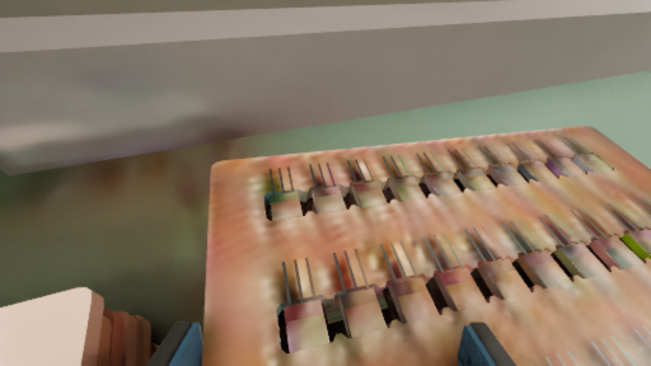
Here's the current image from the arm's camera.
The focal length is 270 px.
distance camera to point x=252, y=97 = 269mm.
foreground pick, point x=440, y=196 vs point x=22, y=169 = Point x=440, y=196.
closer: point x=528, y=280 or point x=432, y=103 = Point x=528, y=280.
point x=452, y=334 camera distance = 115mm.
